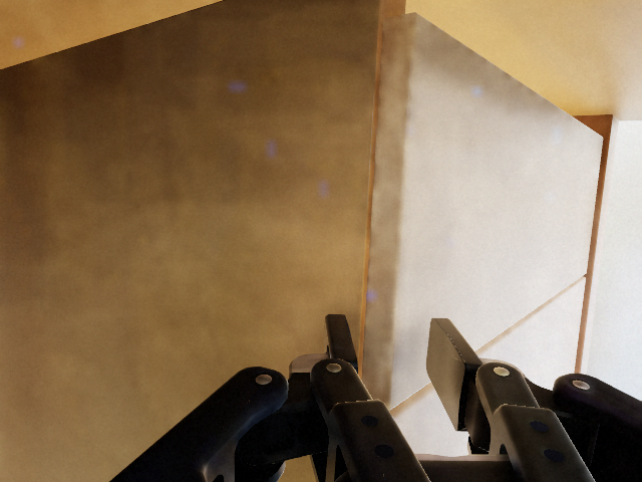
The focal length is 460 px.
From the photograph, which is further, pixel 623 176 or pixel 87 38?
pixel 623 176

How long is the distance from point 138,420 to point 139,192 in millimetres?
137

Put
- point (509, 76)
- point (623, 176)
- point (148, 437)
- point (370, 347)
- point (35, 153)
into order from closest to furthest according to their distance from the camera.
point (370, 347) → point (509, 76) → point (148, 437) → point (35, 153) → point (623, 176)

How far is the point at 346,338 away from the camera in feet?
0.476

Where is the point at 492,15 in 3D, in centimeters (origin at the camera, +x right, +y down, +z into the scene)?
(7.8, -10.2, 21.1)

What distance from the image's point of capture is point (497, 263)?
0.803 feet

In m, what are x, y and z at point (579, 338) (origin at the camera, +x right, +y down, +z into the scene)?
(0.271, 0.103, 0.488)

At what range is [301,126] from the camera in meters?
0.184

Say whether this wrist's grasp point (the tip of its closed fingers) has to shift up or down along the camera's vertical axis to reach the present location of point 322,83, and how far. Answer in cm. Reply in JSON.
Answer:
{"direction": "up", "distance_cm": 9.6}

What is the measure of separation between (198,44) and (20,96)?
223mm

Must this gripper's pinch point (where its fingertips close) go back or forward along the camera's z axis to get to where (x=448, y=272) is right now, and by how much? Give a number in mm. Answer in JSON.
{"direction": "forward", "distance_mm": 26}

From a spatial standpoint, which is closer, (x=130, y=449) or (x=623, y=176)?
(x=130, y=449)

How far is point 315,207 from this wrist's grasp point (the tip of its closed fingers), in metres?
0.057

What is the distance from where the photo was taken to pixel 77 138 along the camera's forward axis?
0.304m

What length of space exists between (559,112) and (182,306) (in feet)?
0.883

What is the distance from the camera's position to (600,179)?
1.529 ft

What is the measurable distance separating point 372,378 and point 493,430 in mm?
68

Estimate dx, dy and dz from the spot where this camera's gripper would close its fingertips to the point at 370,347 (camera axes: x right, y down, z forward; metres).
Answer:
(-0.006, 0.003, 0.000)

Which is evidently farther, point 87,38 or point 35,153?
point 35,153

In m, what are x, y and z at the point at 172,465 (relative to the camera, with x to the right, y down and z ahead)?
(-0.027, 0.041, 0.085)

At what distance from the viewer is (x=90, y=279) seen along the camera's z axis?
30.7 cm

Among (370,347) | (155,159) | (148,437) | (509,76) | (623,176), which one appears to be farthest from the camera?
(623,176)

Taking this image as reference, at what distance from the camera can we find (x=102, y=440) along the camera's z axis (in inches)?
12.29

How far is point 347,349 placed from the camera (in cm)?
13.8

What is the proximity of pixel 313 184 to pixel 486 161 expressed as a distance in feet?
0.285

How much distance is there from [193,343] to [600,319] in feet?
2.628

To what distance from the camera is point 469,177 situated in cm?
20.2
